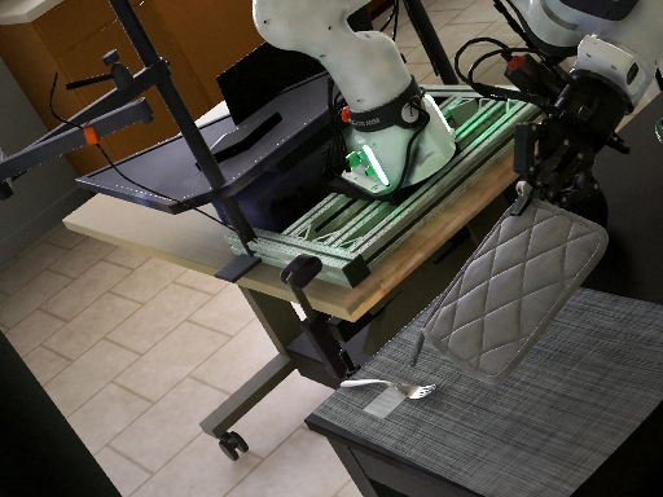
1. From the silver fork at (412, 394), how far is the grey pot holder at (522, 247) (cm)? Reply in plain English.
About 27 cm apart.
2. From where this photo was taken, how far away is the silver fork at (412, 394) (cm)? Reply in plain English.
It's roughly 150 cm from the lens.
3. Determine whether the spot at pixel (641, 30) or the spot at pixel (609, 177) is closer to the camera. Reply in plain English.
The nearer one is the spot at pixel (641, 30).
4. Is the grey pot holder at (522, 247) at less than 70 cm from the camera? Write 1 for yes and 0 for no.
0
